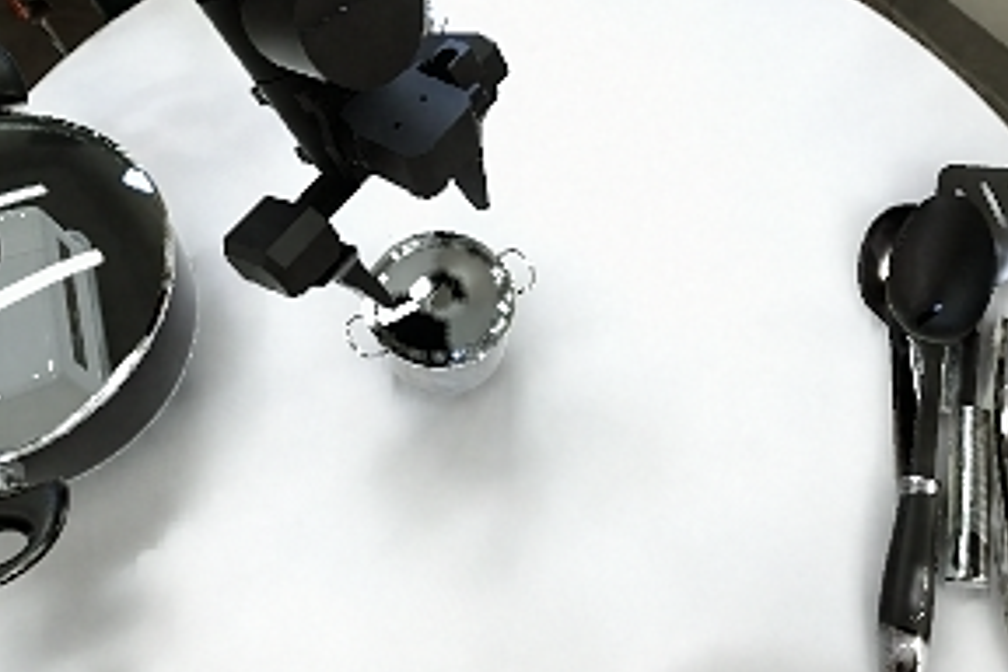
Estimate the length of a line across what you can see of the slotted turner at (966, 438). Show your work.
True size ≈ 17.5 cm
Endpoints: (964, 336), (969, 587)
Size in pixels = sqrt((969 - 964)^2 + (587 - 336)^2) = 251 px
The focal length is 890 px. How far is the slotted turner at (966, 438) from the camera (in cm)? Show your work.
Depth = focal length * true size / size in pixels = 890 * 17.5 / 251 = 62.1 cm
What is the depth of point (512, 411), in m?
0.621
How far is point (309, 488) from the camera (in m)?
0.595
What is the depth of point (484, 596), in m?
0.566
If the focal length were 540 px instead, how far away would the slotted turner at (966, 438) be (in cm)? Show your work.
Depth = focal length * true size / size in pixels = 540 * 17.5 / 251 = 37.6 cm
